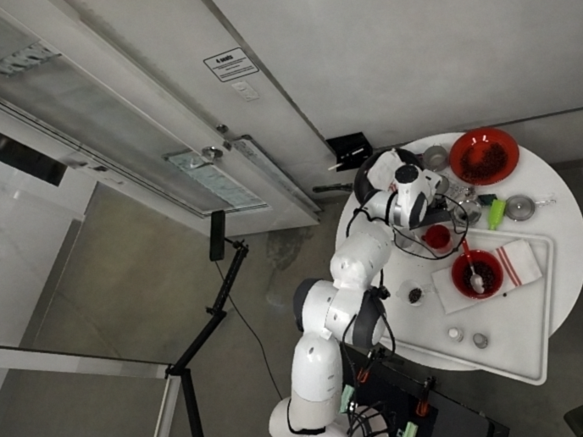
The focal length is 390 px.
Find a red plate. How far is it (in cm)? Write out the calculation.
Pixel: (478, 138)
Opposite edges: (449, 156), (519, 156)
Size in the image = 519 − 449 = 70 px
Physical size ≈ 26.0 cm
Depth = focal length × physical size ÷ size in the image = 390 × 26.0 ÷ 70 = 144.9 cm
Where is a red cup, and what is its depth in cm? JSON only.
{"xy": [443, 240], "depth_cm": 144.8}
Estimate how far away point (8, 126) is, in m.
1.747
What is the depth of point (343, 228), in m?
1.663
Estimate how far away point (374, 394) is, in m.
1.238
